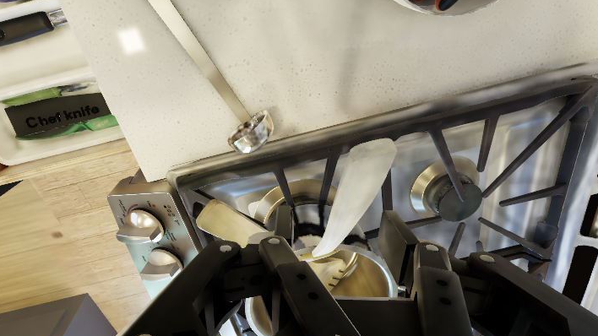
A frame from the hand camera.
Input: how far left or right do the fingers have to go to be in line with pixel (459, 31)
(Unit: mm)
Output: Just about 170 millimeters right.
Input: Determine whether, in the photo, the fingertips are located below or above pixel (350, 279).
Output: In the photo, the fingertips are above pixel (350, 279).
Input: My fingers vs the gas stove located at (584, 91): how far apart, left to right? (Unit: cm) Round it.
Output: Probably 32 centimeters right.
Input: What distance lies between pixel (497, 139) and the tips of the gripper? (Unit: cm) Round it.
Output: Something like 43 centimeters.
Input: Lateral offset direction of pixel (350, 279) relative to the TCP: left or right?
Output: Looks like right.
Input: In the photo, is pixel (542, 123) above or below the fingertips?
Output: In the photo, pixel (542, 123) is above the fingertips.
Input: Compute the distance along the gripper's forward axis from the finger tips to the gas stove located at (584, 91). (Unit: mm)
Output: About 235 millimeters, forward only.
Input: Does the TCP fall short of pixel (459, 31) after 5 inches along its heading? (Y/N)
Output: Y
